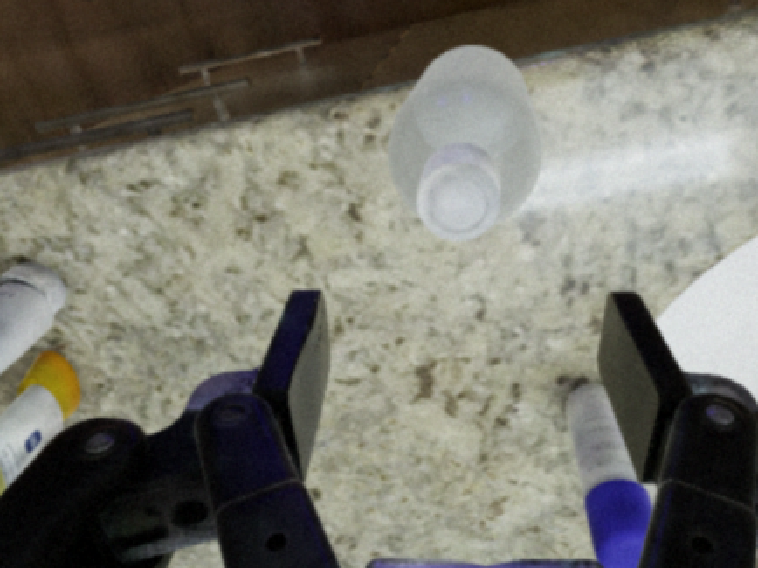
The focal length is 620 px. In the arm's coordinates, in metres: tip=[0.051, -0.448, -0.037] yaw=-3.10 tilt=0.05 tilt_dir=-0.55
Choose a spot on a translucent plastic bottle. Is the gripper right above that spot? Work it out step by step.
Translucent plastic bottle: at (479, 86)
Spot straight below the gripper: (463, 233)
Gap right in the image: about 0.004 m
Gap up in the image: about 0.036 m
Image right, in the arm's axes = (cos(yaw), sin(yaw)) = (cos(-3.10), sin(-3.10)) = (-0.999, -0.042)
Image up, in the arm's axes = (-sin(yaw), cos(yaw)) = (0.042, -0.999)
Move = gap right * image right + gap up * image up = 0.004 * (-0.999, -0.042) + 0.036 * (0.042, -0.999) = (-0.002, -0.036) m
Goal = tip + move = (0.051, -0.448) + (-0.002, -0.036) = (0.049, -0.484) m
Distance to move = sqrt((-0.002)^2 + (-0.036)^2) = 0.036 m
Lined up (within 0.02 m)? 0.036 >= 0.02, so no
